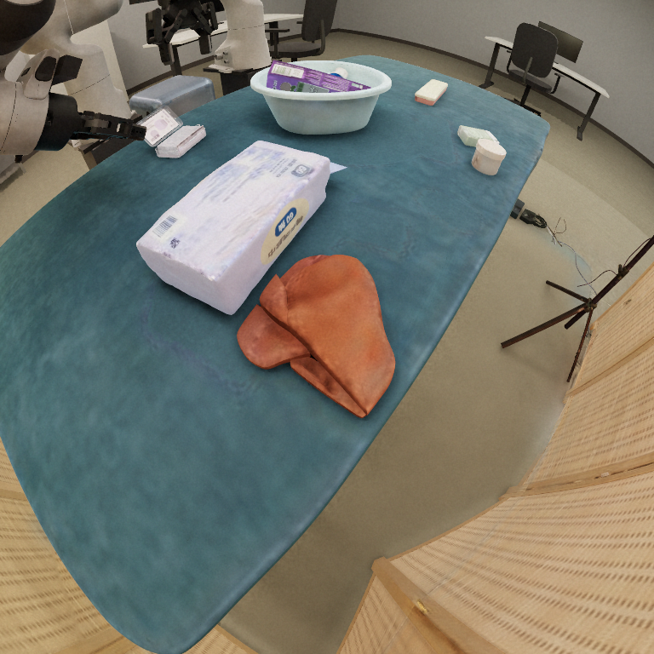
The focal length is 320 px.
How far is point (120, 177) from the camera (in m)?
0.448
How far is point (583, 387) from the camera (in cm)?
95.8
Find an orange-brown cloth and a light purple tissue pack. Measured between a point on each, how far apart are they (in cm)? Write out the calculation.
Orange-brown cloth: at (348, 348), depth ~ 26.9 cm
Light purple tissue pack: at (263, 219), depth ~ 28.0 cm
Difference across the image ~ 13.9 cm
Depth difference = 28.0 - 26.9 = 1.1 cm
Straight-line distance = sqrt(difference across the image**2 + depth difference**2) = sqrt(13.9**2 + 1.1**2) = 13.9 cm
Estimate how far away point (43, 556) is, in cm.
40.1
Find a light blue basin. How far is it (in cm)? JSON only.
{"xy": [335, 112], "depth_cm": 44.7}
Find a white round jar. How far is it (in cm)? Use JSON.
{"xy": [478, 159], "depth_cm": 45.0}
